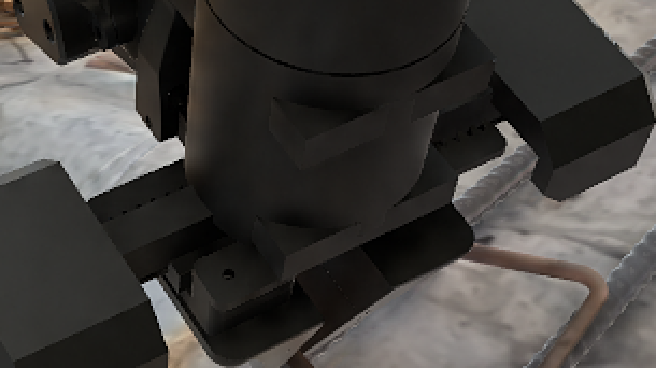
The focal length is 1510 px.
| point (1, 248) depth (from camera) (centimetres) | 33 |
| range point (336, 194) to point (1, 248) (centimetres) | 8 |
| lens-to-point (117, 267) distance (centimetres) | 33 |
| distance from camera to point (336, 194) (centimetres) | 33 |
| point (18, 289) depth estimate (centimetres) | 33 |
